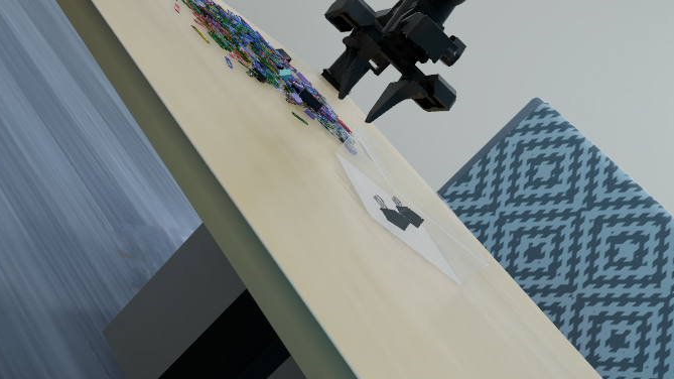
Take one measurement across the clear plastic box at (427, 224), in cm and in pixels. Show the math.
Real span ≈ 20.4 cm
Endpoints: (338, 148), (479, 269)
Span in pixels = √((479 - 338)² + (269 - 148)²) = 186 px
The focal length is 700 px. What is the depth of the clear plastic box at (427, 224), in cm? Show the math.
Distance from the camera = focal length · real span / span in pixels = 700 · 20.4 / 186 = 76.8 cm
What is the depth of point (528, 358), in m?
0.745
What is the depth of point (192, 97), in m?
0.540
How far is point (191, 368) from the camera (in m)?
0.877
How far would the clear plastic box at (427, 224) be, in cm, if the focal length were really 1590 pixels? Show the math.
Distance from the camera = focal length · real span / span in pixels = 1590 · 20.4 / 186 = 174.4 cm
